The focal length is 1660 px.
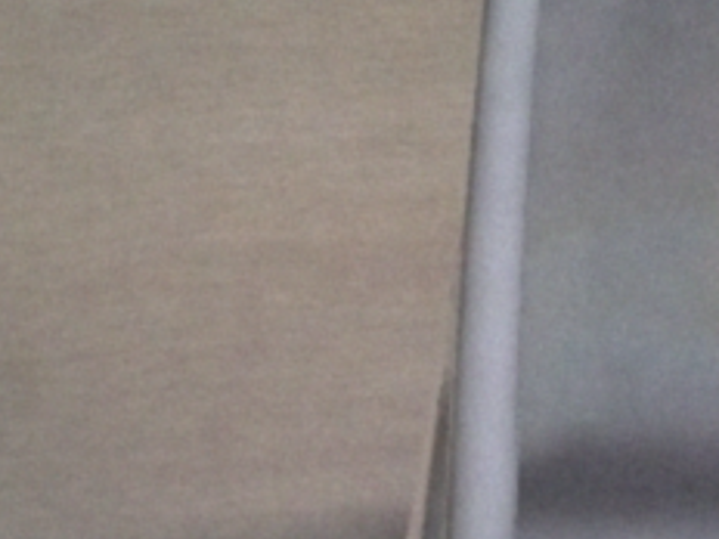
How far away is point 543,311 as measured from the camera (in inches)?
7.99

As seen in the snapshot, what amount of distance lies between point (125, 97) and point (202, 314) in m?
0.042

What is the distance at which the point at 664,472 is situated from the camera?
0.810ft

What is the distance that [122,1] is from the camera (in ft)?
0.936

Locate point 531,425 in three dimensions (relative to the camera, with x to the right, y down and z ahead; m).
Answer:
(0.024, 0.022, 0.233)

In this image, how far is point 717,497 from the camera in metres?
0.247

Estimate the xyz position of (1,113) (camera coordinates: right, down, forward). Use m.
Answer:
(-0.059, -0.026, 0.273)

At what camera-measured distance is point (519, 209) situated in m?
0.101

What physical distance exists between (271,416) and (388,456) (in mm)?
19

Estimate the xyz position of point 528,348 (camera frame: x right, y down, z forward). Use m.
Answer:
(0.021, 0.010, 0.210)

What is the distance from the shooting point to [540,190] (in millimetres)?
173

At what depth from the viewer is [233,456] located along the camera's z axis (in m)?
0.247

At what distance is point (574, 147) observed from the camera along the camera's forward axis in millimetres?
172

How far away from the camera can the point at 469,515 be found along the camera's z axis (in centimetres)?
9.0
